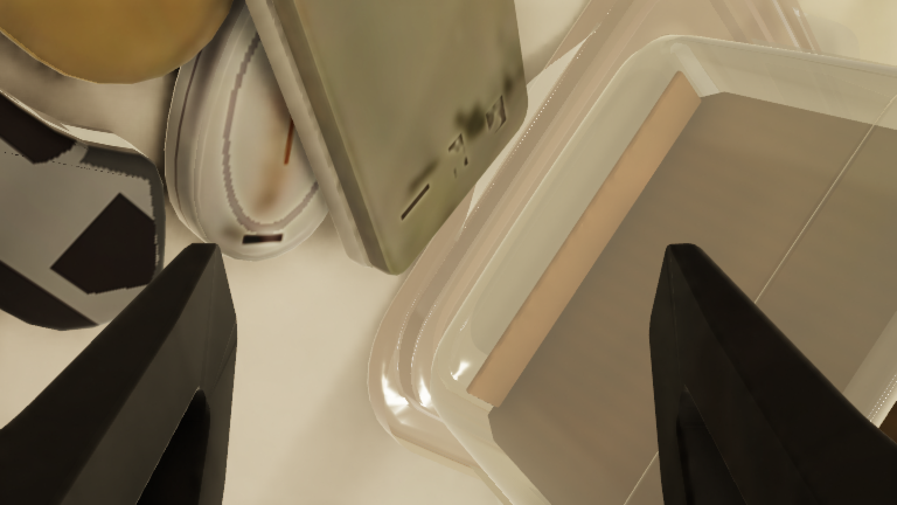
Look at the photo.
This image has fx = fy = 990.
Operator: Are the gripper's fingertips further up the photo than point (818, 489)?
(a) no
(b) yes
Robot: b
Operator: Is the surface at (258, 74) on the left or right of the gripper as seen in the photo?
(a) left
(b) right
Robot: a
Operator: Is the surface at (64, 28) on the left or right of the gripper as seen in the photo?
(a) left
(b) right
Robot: a
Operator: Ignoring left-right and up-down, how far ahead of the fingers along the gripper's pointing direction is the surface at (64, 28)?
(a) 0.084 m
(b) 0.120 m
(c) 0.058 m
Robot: a
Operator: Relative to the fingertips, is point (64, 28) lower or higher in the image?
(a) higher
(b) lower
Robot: a
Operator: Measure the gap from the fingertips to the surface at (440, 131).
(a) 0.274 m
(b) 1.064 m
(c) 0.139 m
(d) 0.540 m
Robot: c
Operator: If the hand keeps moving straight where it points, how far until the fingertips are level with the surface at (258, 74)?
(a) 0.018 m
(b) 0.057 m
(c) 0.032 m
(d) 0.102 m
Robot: d
